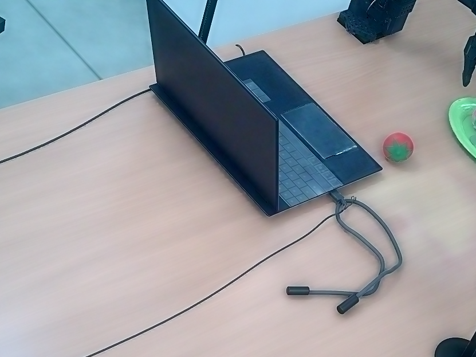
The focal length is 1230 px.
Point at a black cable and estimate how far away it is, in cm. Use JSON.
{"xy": [341, 307], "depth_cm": 185.0}
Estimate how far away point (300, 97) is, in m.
2.171
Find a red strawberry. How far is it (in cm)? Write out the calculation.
Pixel: (400, 152)
Edge pixels: (387, 136), (408, 158)
Span in the image = sqrt((408 - 387)^2 + (158 - 136)^2) = 30 px
Actual span: about 5.2 cm
Depth = focal length * actual span / span in the image = 1230 * 5.2 / 30 = 213.2 cm
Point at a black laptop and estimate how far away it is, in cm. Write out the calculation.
Pixel: (285, 127)
Edge pixels: (148, 16), (326, 193)
Span in the image = sqrt((326 - 148)^2 + (193 - 16)^2) = 251 px
Actual span: about 40.6 cm
Depth = focal length * actual span / span in the image = 1230 * 40.6 / 251 = 199.0 cm
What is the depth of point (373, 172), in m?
2.075
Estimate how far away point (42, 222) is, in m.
1.852
